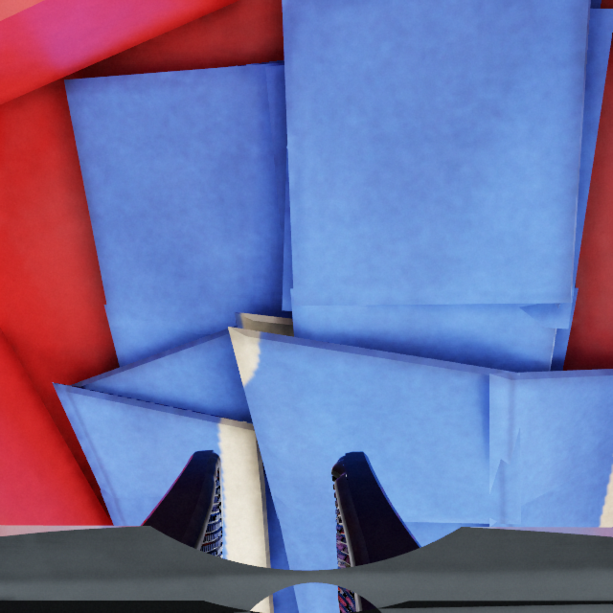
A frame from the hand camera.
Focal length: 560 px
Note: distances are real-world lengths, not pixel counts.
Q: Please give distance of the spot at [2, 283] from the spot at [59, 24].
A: About 4.4 in
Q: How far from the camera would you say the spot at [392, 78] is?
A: About 5.8 in
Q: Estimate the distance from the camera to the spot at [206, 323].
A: About 7.6 in
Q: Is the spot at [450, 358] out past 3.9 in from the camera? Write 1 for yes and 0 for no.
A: 1
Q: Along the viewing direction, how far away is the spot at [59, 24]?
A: About 5.1 in
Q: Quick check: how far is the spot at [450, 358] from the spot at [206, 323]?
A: About 3.2 in
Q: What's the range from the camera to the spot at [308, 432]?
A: About 7.1 in
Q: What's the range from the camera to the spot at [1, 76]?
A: About 6.0 in
